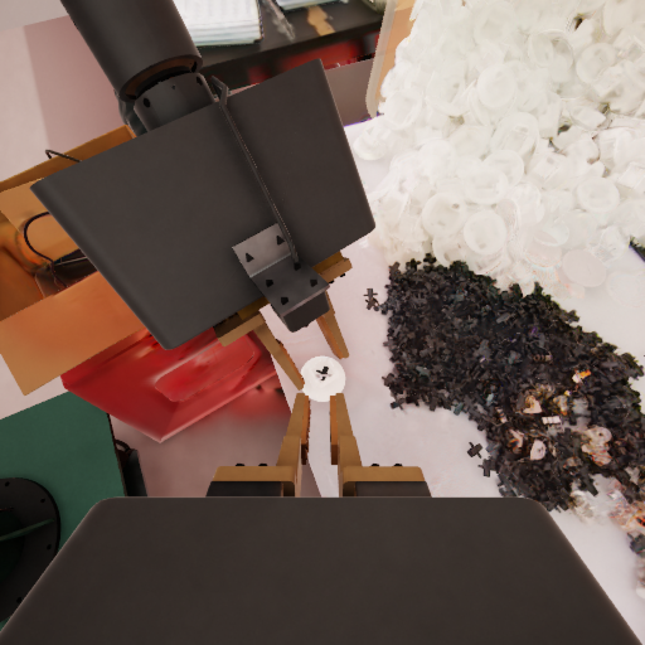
Input: What depth does the camera see the spot at pixel (x=231, y=146) at, in inches? Roughly is fine.
Output: 6 inches.
Input: Find the real distance, not the image one, between the spot at pixel (x=231, y=146) and the spot at pixel (x=468, y=321). Use inches. Roughly is fine.
Output: 8 inches.
Input: From the camera's point of view, is the spot at pixel (x=209, y=96) or the spot at pixel (x=131, y=580) farther away?
Output: The spot at pixel (x=209, y=96).
Input: depth check: the spot at pixel (x=635, y=485) vs the spot at pixel (x=457, y=586), which is farther
Output: The spot at pixel (x=635, y=485).
Input: Depth estimate for the spot at pixel (x=488, y=556), please. Use inches. Roughly is fine.
Output: 3 inches.
